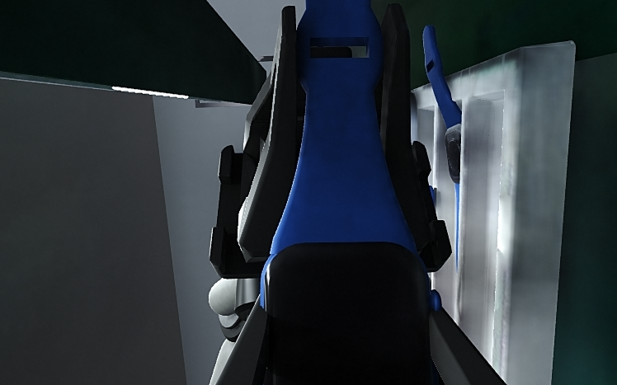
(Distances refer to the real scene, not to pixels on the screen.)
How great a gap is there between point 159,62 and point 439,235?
821 mm

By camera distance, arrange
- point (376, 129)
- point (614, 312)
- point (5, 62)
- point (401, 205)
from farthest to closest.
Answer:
point (5, 62) > point (614, 312) > point (401, 205) > point (376, 129)

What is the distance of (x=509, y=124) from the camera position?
216 millimetres

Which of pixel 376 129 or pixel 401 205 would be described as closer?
pixel 376 129

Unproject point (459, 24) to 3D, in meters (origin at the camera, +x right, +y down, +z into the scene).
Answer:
(0.139, -0.154, 0.345)

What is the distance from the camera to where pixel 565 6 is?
209 mm

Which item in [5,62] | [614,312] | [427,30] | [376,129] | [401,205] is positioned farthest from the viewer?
[5,62]

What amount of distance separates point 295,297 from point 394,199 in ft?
0.116

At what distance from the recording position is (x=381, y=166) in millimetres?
98

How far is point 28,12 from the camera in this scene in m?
0.425

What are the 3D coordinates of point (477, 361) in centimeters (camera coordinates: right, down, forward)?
(3.4, 3.5, 7.7)

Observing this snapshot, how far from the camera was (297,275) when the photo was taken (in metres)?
0.092

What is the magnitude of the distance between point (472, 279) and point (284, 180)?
0.226 m

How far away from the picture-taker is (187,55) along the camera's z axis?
1034 mm

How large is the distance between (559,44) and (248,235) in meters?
0.194

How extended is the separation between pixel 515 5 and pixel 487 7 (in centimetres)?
4.3

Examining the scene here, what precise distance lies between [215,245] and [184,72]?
0.951 m

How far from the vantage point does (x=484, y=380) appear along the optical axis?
72 millimetres

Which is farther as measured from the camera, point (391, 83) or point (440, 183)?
point (440, 183)

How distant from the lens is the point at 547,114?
0.677ft

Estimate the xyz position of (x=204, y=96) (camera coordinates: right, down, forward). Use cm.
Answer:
(-33.2, -30.4, 119.6)

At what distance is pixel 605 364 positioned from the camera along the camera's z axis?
0.615 ft

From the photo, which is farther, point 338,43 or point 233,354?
point 338,43
